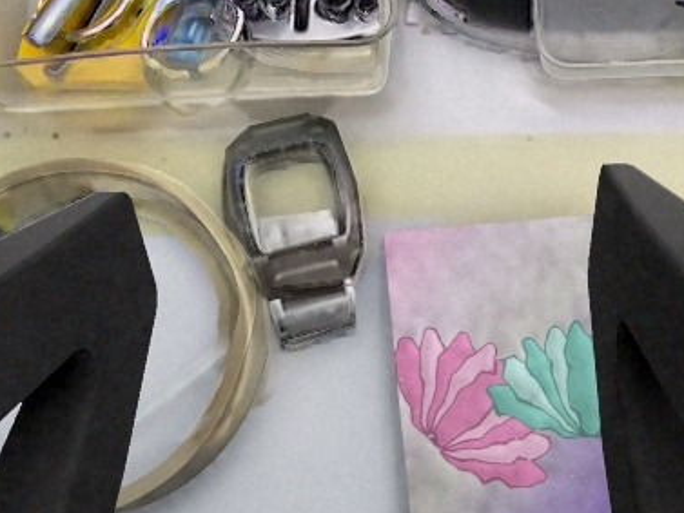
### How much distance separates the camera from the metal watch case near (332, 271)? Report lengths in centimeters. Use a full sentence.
The photo places the metal watch case near (332, 271) at a depth of 21.7 centimetres.

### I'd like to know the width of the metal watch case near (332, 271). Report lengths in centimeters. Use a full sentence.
To fit around the metal watch case near (332, 271), the fingers should spread 3.1 centimetres.

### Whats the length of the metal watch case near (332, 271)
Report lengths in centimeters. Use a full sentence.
Taking its longest dimension, the metal watch case near (332, 271) measures about 5.9 centimetres.

